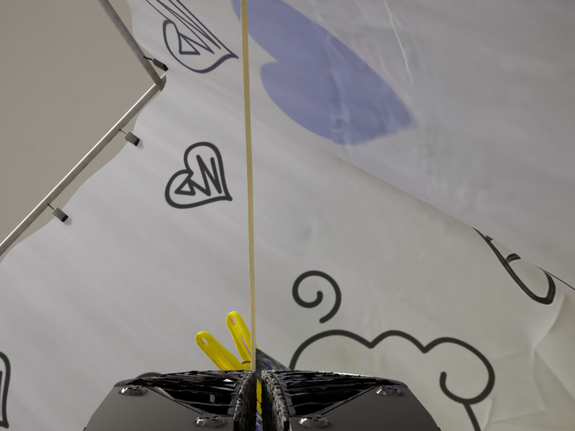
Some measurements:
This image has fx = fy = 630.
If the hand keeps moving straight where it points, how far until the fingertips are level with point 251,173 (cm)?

Estimated 7.5 centimeters.

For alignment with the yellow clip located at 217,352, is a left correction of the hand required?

Yes.

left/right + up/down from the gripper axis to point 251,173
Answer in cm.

Move the gripper 0.2 centimeters to the left and 6.6 centimeters up.

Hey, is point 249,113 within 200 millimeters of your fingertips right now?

Yes.

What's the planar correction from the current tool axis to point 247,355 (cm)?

Aligning the claw with point 247,355 in the gripper's own frame takes 0.5 centimeters to the left and 2.4 centimeters down.

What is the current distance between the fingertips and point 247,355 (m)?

Roughly 0.165 meters.

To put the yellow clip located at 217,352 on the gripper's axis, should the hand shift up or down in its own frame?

The gripper should go down.

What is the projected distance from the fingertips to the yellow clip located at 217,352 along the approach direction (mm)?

149 millimeters in the pointing direction.

